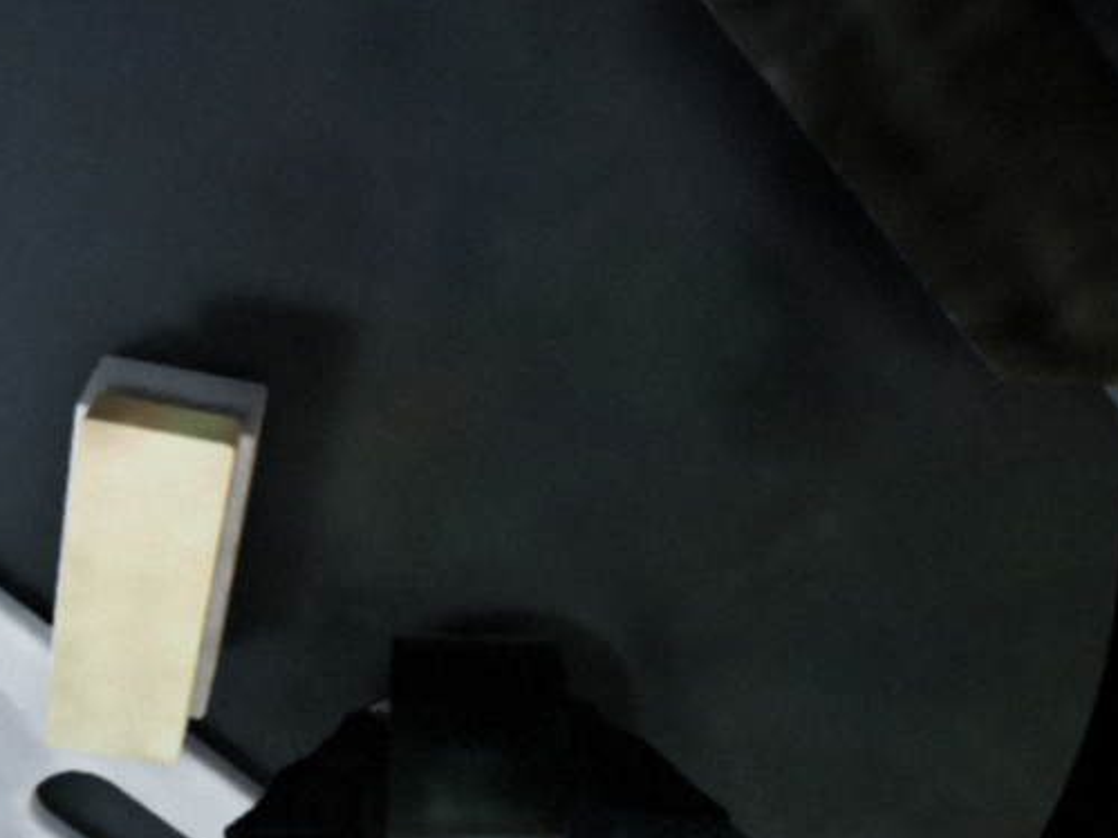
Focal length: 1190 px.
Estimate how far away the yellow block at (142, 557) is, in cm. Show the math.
Real size ≈ 7.8 cm
Edges: (106, 755), (177, 367)
Apparent size = sqrt((177 - 106)^2 + (755 - 367)^2) = 394 px
Depth = focal length * real size / apparent size = 1190 * 7.8 / 394 = 23.6 cm
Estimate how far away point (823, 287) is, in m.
0.23
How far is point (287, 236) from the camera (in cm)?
22.2
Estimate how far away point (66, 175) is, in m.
0.22
